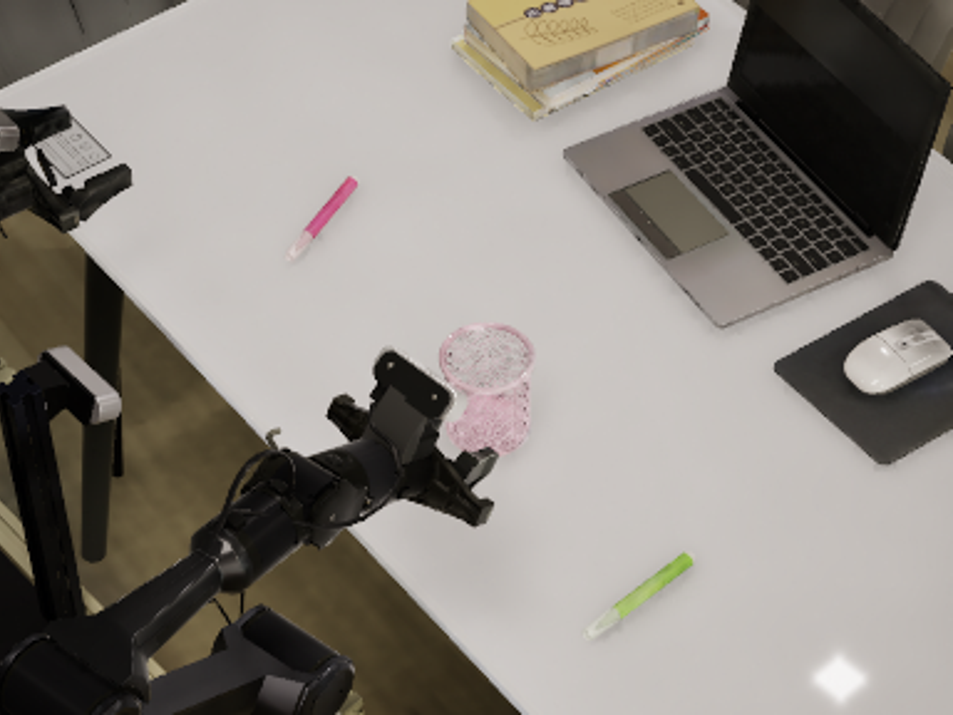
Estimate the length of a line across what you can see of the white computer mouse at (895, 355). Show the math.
Physical span ≈ 5.4 cm
Endpoints: (883, 332), (909, 381)
Apparent span = √((909 − 883)² + (381 − 332)²) = 55 px
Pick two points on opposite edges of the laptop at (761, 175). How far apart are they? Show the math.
Physical span ≈ 31.9 cm
Endpoints: (656, 260), (917, 52)
Apparent span = √((917 − 656)² + (260 − 52)²) = 334 px
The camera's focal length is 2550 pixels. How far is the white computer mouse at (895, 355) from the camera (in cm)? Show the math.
Distance = focal length × physical span / apparent span = 2550 × 5.4 / 55 = 250.4 cm
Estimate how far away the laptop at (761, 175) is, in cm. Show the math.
Distance = focal length × physical span / apparent span = 2550 × 31.9 / 334 = 243.5 cm
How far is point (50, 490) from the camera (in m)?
2.158
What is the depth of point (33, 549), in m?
2.220
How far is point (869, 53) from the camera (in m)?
2.455
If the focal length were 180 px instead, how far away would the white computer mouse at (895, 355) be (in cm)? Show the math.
Distance = focal length × physical span / apparent span = 180 × 5.4 / 55 = 17.7 cm
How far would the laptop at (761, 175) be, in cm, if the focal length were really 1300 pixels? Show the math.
Distance = focal length × physical span / apparent span = 1300 × 31.9 / 334 = 124.2 cm
